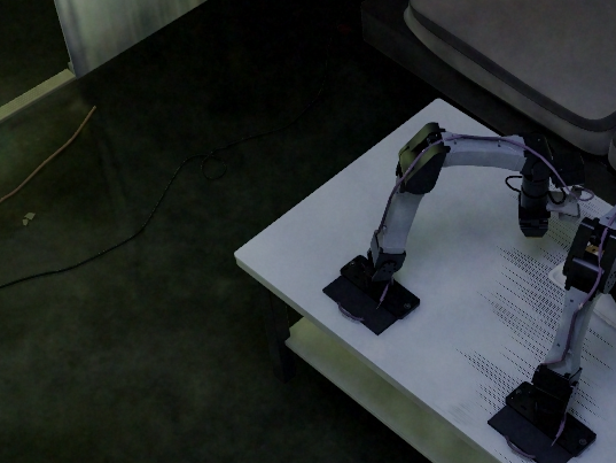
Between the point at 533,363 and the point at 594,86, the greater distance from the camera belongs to the point at 594,86.
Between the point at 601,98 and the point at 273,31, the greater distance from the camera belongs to the point at 273,31.
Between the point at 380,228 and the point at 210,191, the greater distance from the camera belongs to the point at 210,191.
